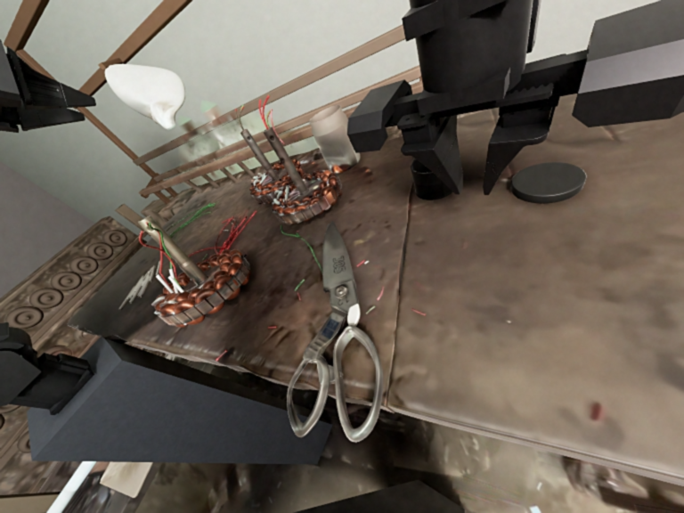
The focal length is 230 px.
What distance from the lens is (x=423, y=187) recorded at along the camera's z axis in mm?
318

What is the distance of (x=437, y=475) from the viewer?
76.6 centimetres

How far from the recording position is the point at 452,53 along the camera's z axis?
121 millimetres

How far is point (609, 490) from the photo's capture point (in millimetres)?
607

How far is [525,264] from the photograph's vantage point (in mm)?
217

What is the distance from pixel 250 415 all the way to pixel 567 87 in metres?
0.801

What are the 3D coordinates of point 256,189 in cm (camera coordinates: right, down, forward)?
(-20.1, -15.7, 52.9)

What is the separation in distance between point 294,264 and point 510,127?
29.8 cm

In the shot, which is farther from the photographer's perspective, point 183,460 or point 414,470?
point 414,470

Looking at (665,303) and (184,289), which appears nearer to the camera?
(665,303)

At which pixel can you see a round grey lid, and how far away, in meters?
(559, 184), 0.245 meters

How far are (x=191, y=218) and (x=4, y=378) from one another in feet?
1.525

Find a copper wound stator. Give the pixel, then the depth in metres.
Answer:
(179,305), 0.289 metres

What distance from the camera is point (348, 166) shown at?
1.597 ft

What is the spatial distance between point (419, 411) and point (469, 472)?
0.880 metres

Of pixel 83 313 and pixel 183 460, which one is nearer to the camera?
pixel 183 460

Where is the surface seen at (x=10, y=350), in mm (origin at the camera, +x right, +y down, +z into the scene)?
(-448, 127, 306)

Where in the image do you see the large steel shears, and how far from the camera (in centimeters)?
(331, 272), 30.2 centimeters

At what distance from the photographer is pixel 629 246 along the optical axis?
19.2 centimetres

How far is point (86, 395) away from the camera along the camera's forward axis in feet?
1.164
